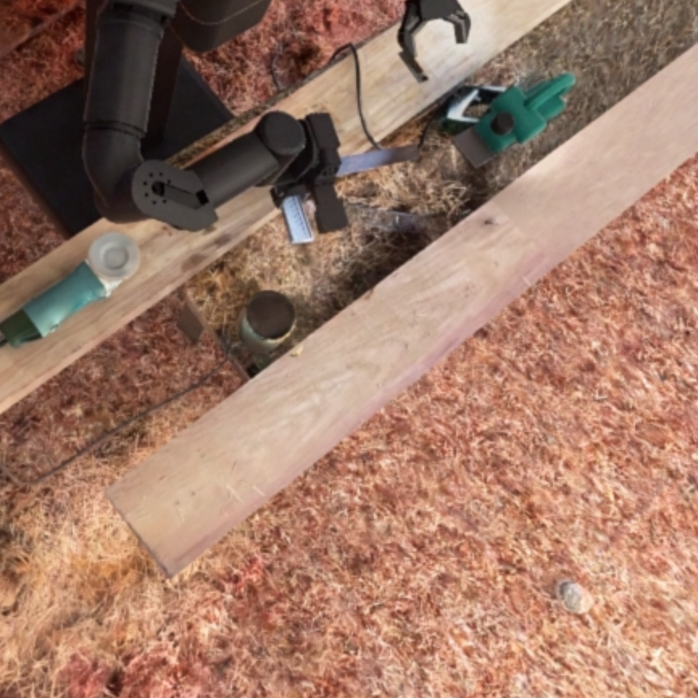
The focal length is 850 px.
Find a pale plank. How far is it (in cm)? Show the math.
Pixel: (468, 266)
Endpoints: (421, 251), (479, 328)
Apparent size = sqrt((479 - 421)**2 + (328 - 251)**2) = 96 px
Actual size ~ 18.2 cm
Distance = focal length * actual size / apparent size = 850 * 18.2 / 96 = 161.1 cm
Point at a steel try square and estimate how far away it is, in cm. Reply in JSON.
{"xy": [369, 163], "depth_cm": 161.8}
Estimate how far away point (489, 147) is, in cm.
180.4
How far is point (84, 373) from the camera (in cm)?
220.7
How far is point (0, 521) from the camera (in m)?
1.947
